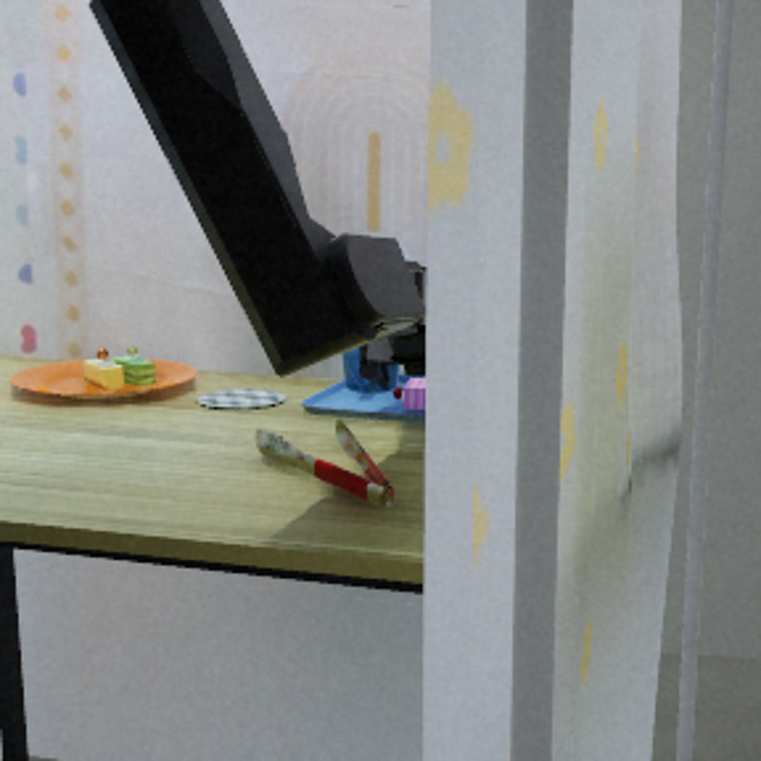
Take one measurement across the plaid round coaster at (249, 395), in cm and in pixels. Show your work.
Real span: about 10.9 cm
Edges: (198, 398), (287, 398)
Apparent span = 287 - 198 = 89 px
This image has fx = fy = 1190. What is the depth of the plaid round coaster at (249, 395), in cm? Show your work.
Distance from the camera = focal length * real span / apparent span = 1190 * 10.9 / 89 = 145.7 cm
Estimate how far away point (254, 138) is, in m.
0.939
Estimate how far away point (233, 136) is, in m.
0.938
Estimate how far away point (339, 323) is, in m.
0.971
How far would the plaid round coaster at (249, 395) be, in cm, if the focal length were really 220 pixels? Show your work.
Distance from the camera = focal length * real span / apparent span = 220 * 10.9 / 89 = 26.9 cm
